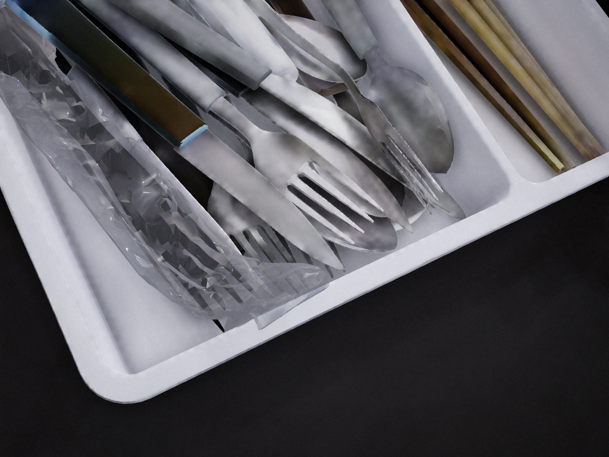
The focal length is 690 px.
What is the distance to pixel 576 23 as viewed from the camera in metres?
0.349

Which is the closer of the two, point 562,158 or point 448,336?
point 448,336

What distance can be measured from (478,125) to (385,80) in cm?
5.1

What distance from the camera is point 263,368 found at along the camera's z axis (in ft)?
0.974

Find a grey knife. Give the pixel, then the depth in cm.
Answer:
[308,99], 31.8 cm

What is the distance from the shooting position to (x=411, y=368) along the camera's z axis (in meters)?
0.307

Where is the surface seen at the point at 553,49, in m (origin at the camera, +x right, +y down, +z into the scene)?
(0.133, -0.096, 0.367)

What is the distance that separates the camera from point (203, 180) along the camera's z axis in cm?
31.1

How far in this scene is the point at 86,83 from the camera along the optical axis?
11.95 inches

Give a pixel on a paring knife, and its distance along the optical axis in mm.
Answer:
(146, 100), 295 mm

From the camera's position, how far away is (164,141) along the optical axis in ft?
1.035

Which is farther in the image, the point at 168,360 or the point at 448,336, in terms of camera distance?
the point at 448,336

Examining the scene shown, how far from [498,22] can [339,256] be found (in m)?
0.162

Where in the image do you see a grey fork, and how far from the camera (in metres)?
(276, 155), 0.304 metres

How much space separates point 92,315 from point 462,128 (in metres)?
0.178

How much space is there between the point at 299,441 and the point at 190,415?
0.047 meters

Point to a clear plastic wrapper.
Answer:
(199, 258)

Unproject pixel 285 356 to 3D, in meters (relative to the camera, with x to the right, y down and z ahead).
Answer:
(-0.008, 0.056, 0.300)

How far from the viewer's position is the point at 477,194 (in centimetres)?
31.5

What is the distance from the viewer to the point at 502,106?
35.6cm

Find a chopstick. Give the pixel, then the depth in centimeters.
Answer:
[529, 82], 36.2 centimeters

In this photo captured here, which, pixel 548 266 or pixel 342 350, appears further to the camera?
pixel 548 266
